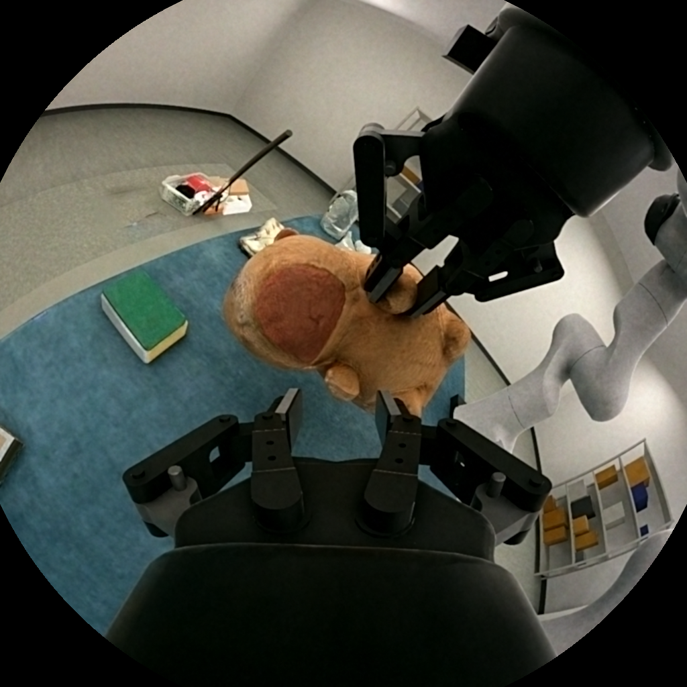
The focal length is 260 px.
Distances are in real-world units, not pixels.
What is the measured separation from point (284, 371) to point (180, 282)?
0.203 metres

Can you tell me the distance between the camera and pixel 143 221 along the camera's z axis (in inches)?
45.11

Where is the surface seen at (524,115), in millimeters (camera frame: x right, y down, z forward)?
(54, -68, 43)

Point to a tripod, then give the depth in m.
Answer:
(286, 133), 0.735 m

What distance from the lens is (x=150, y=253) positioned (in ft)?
3.579

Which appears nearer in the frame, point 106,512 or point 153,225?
point 106,512

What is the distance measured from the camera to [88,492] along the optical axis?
5.03 inches

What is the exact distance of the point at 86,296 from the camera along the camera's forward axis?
0.210 meters

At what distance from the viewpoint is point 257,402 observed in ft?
1.019

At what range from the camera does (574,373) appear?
0.370m

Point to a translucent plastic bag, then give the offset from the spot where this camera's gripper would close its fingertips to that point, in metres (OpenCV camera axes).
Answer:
[332,220], offset (-0.029, -0.387, 0.537)

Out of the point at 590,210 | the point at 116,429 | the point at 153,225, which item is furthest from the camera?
the point at 153,225

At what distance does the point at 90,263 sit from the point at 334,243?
1.227m

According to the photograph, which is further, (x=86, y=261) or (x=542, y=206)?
(x=86, y=261)

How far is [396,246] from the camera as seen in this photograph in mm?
124

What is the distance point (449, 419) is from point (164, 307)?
0.307 m

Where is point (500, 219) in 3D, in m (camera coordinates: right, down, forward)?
(0.071, -0.057, 0.095)

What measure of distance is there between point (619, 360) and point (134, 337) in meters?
0.720

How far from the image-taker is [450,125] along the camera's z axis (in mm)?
67
